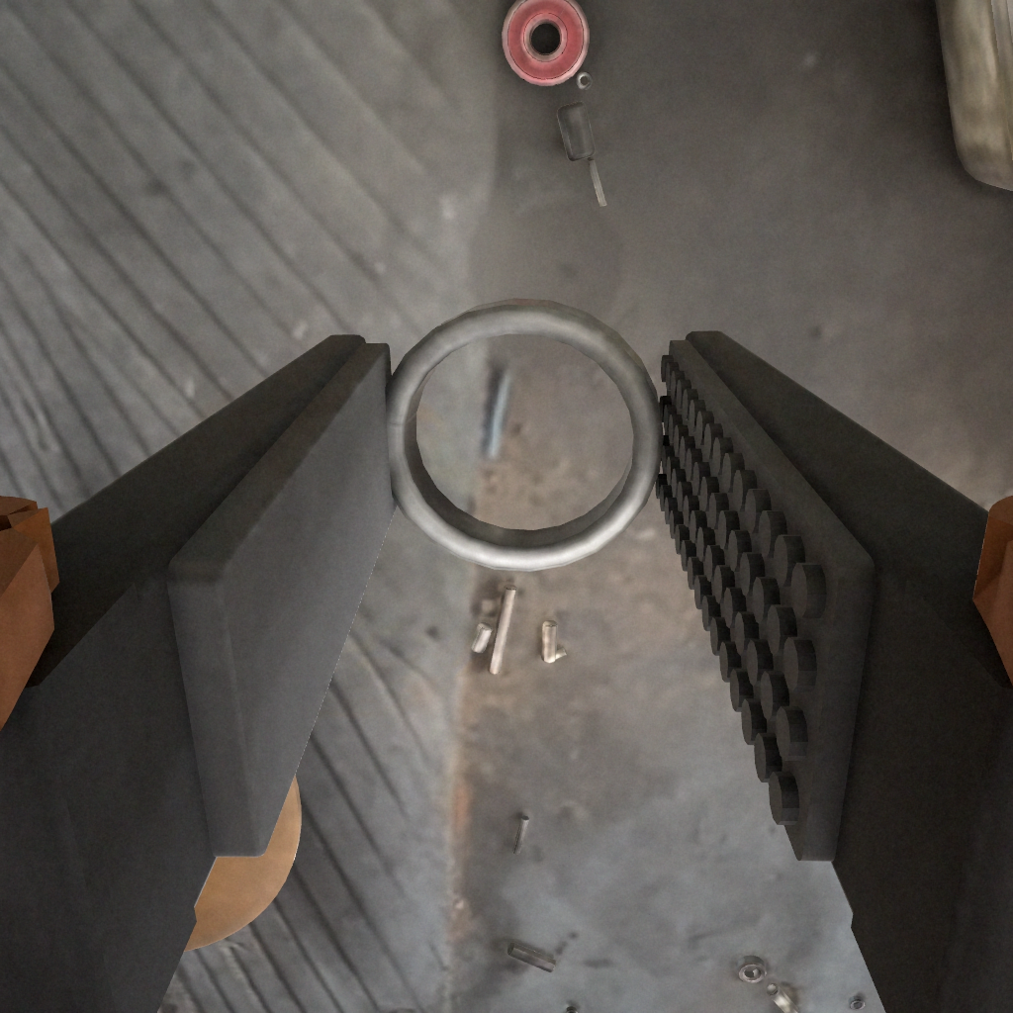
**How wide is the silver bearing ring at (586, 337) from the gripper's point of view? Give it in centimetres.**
3.2 centimetres

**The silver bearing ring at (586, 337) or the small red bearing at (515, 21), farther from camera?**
the small red bearing

